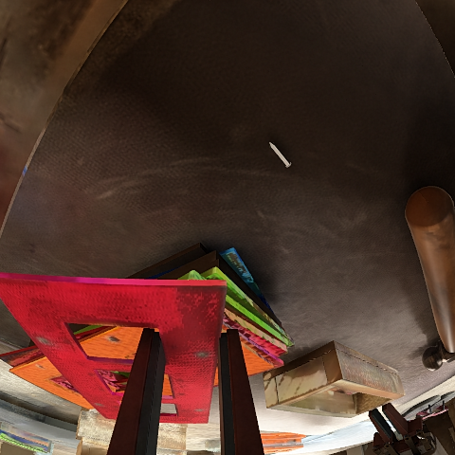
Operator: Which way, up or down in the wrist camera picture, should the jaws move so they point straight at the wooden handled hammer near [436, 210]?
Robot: up
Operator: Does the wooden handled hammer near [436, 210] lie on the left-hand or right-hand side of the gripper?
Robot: right
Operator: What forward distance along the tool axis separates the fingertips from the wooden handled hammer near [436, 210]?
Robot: 0.027 metres
